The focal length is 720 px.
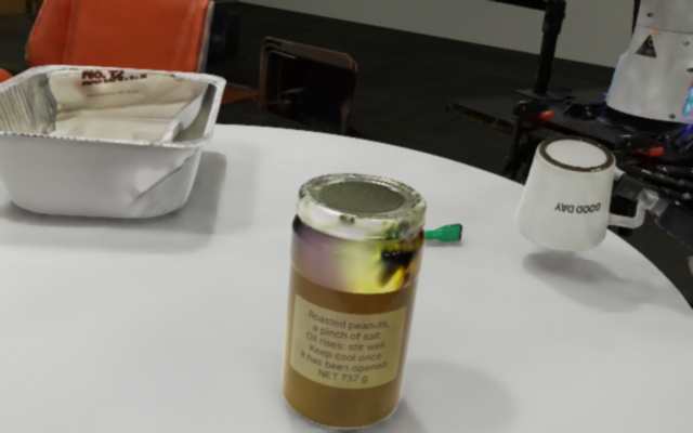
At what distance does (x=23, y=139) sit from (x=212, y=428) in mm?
386

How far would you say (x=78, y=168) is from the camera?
0.731m

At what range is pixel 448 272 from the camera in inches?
28.92

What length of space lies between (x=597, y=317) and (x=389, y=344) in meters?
0.291

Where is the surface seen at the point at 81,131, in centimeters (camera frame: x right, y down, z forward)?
(-33.9, -10.9, 92.3)

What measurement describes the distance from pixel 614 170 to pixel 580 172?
47mm

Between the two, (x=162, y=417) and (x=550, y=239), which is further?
(x=550, y=239)

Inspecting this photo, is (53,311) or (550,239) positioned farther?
(550,239)

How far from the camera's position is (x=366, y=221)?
431 mm

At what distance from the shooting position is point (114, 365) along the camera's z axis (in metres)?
0.535

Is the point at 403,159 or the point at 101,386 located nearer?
the point at 101,386

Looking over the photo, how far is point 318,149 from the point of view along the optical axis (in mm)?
1077

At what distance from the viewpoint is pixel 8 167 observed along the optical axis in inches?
28.76

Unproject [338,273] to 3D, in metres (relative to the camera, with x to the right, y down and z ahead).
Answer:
(-0.005, 0.035, 0.443)

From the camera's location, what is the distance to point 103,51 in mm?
2110

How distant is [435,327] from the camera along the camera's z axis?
2.068ft

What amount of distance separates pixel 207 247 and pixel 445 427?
332 millimetres
